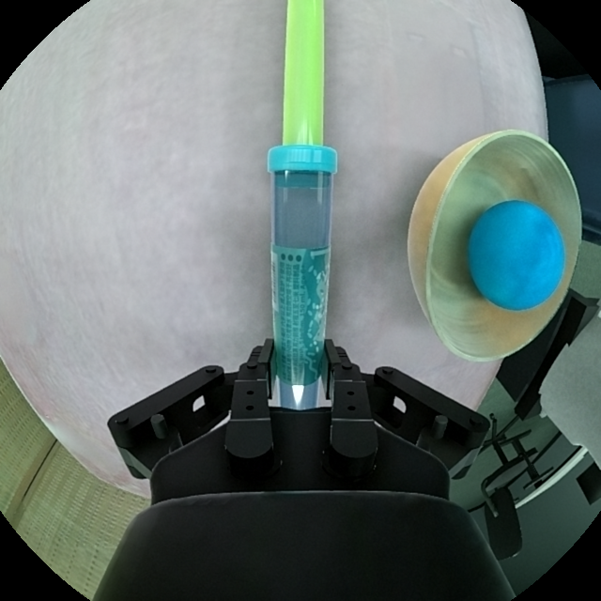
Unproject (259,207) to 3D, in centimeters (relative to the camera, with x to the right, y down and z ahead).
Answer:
(-2.2, -5.1, 13.1)

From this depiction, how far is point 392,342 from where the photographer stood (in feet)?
0.562

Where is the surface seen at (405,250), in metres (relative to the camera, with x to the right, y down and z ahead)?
(0.063, -0.030, 0.142)

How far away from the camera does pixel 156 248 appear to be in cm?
13.9

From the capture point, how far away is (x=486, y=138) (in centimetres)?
6.2

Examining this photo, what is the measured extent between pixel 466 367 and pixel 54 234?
0.366m

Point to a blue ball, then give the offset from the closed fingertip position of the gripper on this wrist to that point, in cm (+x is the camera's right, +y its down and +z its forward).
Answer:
[514,274], offset (10.0, -4.7, -6.4)

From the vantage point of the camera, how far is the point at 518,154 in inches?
3.12

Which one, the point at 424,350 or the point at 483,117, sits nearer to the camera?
the point at 483,117

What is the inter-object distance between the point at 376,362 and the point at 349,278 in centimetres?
7.1

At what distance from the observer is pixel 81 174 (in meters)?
0.111

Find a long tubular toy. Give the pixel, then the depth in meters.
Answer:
(296, 210), 0.097 meters

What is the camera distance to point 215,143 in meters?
0.113

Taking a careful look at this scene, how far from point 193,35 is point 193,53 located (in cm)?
1.6

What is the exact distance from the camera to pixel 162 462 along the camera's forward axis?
0.170ft

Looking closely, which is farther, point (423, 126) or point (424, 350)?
point (424, 350)

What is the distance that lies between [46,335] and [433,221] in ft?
1.114

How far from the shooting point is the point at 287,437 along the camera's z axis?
6.8cm

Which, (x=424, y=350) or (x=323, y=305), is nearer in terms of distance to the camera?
(x=323, y=305)
